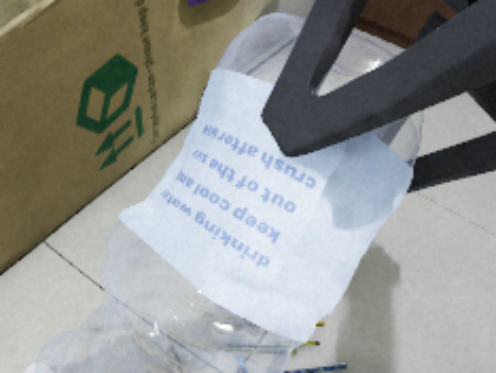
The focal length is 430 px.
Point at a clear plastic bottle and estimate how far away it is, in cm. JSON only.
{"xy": [213, 246], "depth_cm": 10.3}
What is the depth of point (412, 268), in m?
0.768
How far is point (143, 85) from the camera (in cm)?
75.8
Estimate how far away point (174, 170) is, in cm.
12.8
